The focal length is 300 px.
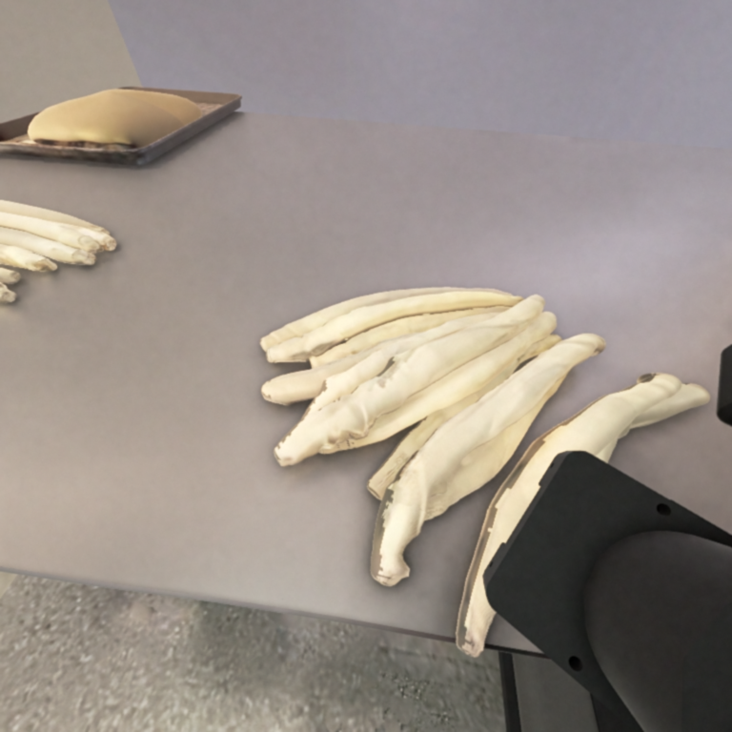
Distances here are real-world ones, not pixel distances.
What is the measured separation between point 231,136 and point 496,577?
1.184 meters

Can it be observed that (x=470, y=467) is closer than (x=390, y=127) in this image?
Yes

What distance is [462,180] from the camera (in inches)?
29.26

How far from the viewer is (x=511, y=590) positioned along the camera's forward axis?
0.346 feet

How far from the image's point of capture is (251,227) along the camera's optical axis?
0.567 meters

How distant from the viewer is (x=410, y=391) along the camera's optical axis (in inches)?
11.43

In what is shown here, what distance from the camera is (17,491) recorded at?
265 millimetres

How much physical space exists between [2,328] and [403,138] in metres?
1.039

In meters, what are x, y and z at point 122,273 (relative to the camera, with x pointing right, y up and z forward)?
(-0.375, 0.143, 0.467)

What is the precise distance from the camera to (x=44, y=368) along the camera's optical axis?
349 millimetres

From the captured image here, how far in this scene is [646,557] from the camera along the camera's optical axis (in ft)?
0.283

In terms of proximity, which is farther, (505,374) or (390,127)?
(390,127)

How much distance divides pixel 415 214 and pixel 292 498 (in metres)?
0.577

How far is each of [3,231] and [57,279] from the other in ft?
0.516

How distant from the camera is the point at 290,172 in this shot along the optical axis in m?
0.739

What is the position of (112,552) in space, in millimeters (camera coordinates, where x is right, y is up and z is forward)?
(-200, -147, 239)

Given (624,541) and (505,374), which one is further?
(505,374)
